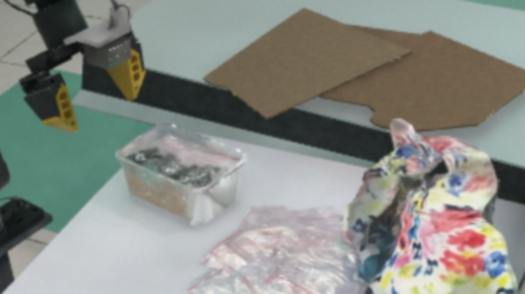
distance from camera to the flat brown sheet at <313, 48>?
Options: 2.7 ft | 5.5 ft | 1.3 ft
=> 5.5 ft
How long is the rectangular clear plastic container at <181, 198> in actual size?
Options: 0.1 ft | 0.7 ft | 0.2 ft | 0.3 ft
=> 0.7 ft
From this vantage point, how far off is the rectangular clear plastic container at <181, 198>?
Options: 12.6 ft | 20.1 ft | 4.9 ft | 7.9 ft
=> 4.9 ft
